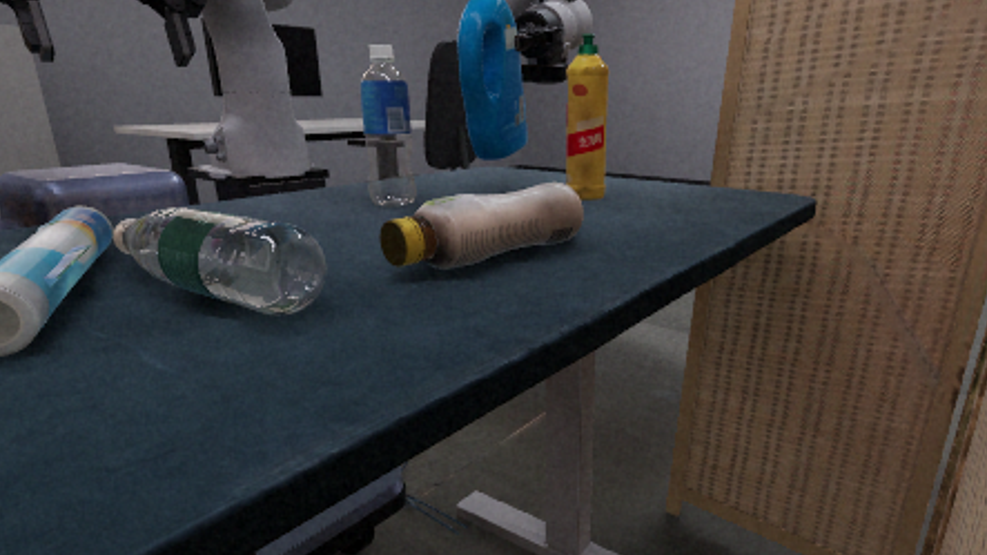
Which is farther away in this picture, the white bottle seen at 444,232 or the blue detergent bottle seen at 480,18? The blue detergent bottle
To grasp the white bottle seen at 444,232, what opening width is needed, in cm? About 5.5 cm
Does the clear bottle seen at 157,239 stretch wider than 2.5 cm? Yes
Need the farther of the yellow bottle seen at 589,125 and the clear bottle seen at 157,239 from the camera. The yellow bottle
